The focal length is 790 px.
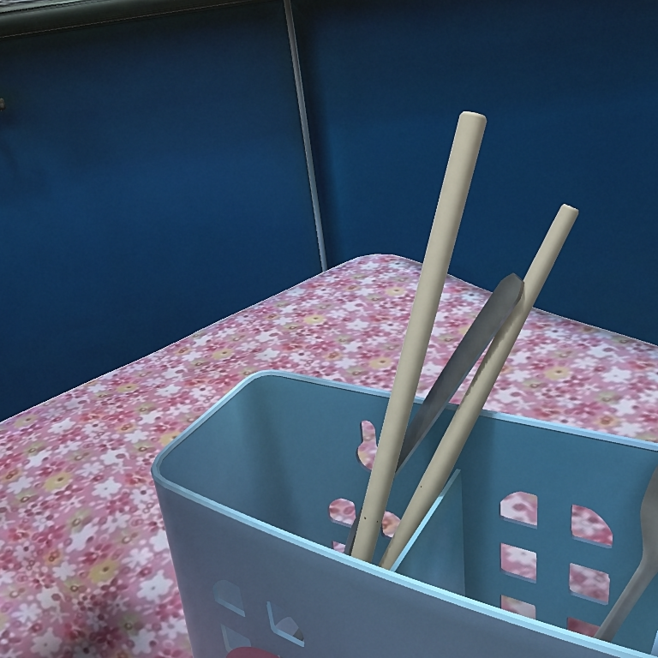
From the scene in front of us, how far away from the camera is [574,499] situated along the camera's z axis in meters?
0.212

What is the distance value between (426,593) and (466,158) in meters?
0.105

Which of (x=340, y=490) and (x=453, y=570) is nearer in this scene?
(x=453, y=570)

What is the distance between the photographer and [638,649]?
0.724ft

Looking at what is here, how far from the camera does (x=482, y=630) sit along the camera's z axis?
160mm

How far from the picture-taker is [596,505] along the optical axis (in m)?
0.209

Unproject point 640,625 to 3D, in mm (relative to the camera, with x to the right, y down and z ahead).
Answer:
(86, 82, 217)

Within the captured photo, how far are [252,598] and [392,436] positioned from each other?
0.056 meters

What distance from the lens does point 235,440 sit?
0.812ft

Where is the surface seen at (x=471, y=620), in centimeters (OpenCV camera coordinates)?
(2.9, 5.9, 16.0)

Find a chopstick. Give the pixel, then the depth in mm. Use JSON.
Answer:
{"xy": [565, 223], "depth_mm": 197}

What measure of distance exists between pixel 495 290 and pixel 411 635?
0.298 ft

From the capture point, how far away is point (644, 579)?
18.9cm

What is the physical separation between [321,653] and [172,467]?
0.065 meters

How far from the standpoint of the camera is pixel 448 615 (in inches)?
6.44

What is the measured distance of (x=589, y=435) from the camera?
20.2 centimetres

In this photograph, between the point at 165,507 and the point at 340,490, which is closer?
the point at 165,507

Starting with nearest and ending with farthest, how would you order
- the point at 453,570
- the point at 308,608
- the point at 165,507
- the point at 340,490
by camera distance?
the point at 308,608 < the point at 165,507 < the point at 453,570 < the point at 340,490
